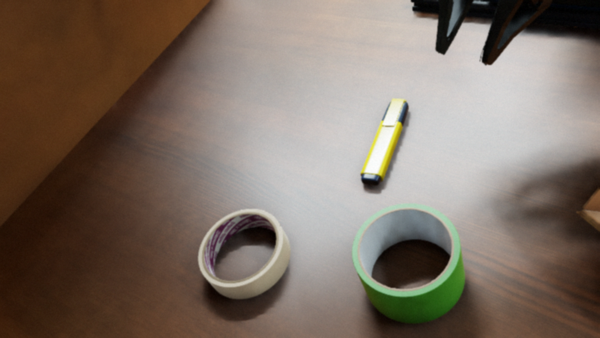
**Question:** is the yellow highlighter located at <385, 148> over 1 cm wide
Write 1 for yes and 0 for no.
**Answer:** 1

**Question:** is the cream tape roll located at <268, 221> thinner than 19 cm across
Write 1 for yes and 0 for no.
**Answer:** 1

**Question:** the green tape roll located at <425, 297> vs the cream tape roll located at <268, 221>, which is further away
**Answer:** cream tape roll

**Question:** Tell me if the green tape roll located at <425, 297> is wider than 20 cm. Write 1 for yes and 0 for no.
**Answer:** 0

